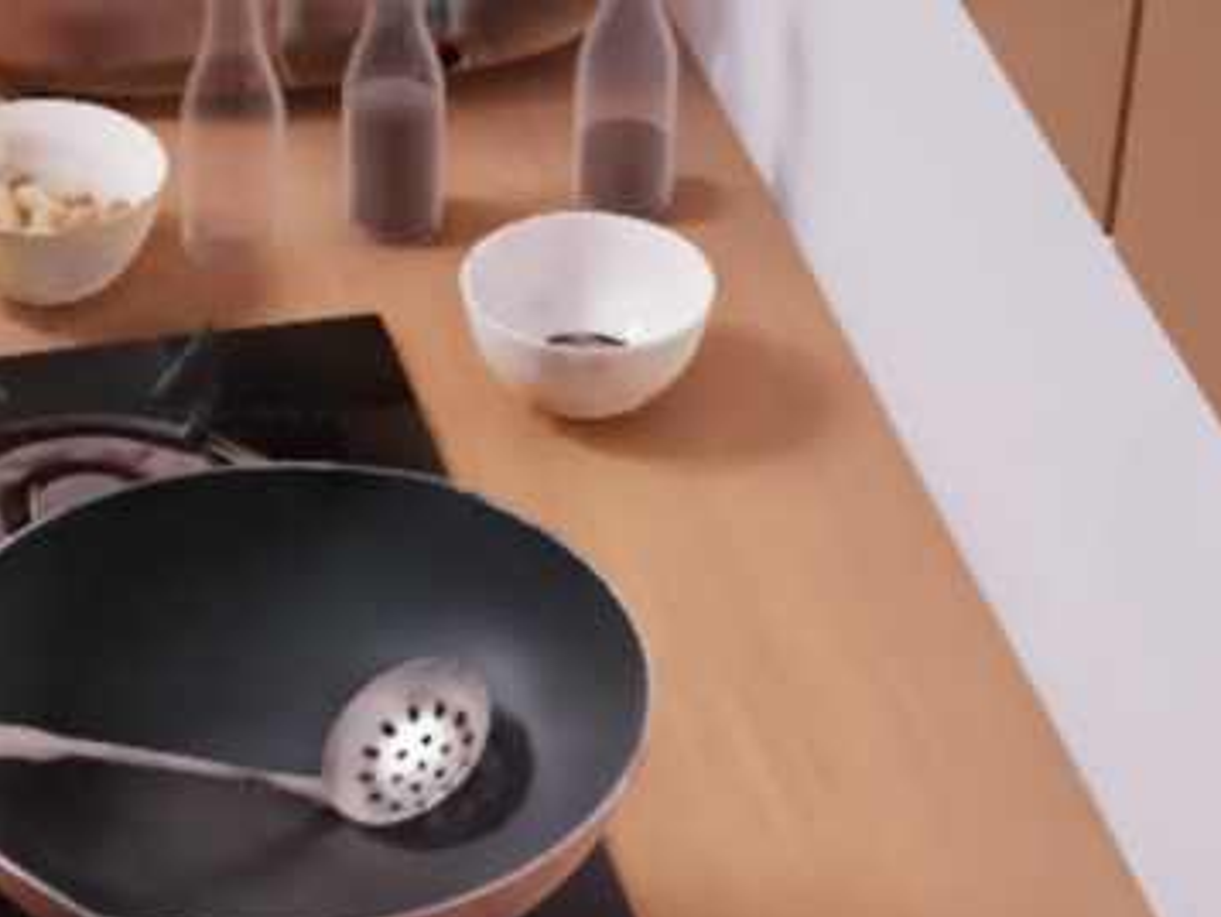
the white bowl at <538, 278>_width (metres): 0.11
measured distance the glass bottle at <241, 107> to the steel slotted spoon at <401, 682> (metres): 0.51
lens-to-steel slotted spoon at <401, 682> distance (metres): 2.09
